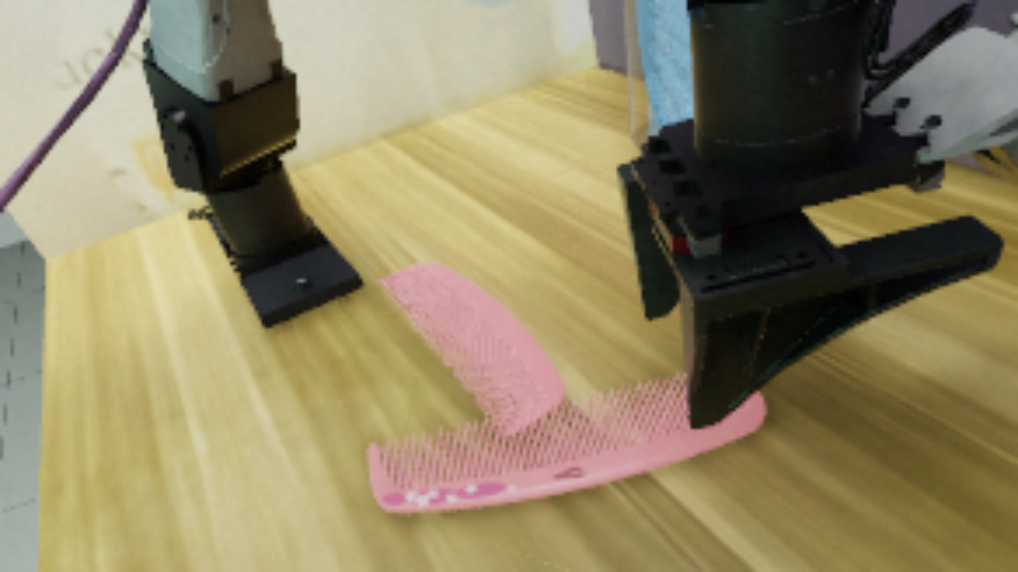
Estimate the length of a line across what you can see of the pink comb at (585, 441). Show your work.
Real span ≈ 19.2 cm
Opposite edges: (373, 490), (763, 401)
Span in pixels = √((763 − 373)² + (490 − 401)²) = 400 px
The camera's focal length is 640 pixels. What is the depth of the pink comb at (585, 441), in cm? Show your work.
Depth = focal length × real span ÷ span in pixels = 640 × 19.2 ÷ 400 = 30.7 cm
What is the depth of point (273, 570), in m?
0.285
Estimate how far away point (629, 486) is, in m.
0.290
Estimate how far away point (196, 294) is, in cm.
49.4
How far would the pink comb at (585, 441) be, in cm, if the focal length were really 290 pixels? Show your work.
Depth = focal length × real span ÷ span in pixels = 290 × 19.2 ÷ 400 = 13.9 cm
